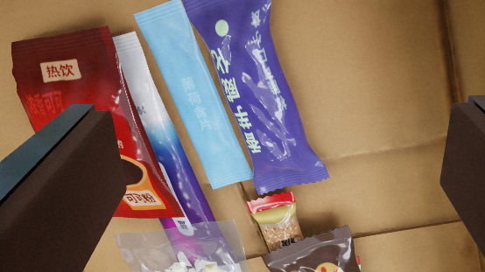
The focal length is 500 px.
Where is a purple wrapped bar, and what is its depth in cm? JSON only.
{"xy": [268, 142], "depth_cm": 24.6}
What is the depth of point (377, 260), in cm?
30.6
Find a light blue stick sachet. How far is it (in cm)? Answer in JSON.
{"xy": [189, 65], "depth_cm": 24.2}
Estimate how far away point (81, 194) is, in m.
0.068
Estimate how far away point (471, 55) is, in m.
0.196
